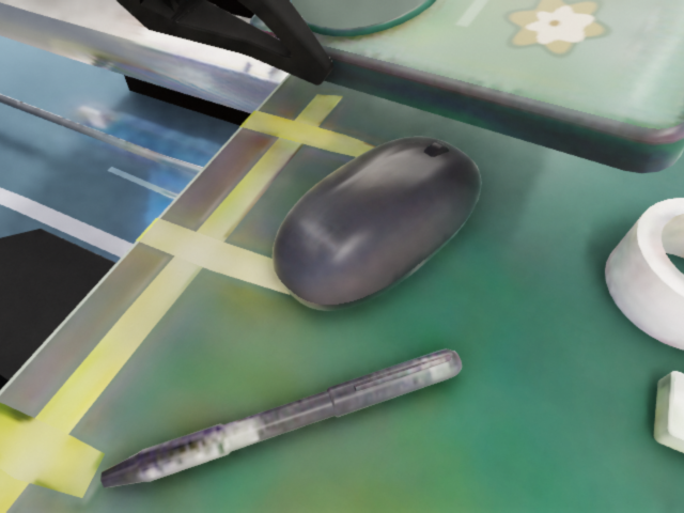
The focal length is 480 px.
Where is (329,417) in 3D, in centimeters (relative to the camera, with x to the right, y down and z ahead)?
(-0.4, 5.5, 16.3)

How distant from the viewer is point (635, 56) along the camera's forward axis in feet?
0.467

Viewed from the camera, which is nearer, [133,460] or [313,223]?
[133,460]

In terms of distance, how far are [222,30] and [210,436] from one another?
0.487ft

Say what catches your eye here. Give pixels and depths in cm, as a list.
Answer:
- white tape roll (635, 261): 18.3 cm
- black mouse (343, 262): 17.4 cm
- pen (137, 468): 14.6 cm

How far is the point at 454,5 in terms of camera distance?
17.3cm

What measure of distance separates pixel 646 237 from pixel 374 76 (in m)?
0.118

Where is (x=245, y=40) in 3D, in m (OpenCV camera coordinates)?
(-0.037, -0.083, 0.184)

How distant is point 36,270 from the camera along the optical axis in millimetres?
760

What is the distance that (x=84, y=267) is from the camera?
766 mm

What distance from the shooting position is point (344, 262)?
174 millimetres

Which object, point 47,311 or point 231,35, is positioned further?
point 47,311

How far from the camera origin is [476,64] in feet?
0.508

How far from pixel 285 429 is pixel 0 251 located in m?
0.831

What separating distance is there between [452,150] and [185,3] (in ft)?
0.412

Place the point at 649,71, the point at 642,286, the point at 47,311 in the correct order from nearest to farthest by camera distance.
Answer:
the point at 649,71, the point at 642,286, the point at 47,311

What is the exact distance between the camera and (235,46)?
0.619ft

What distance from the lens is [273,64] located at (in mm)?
190
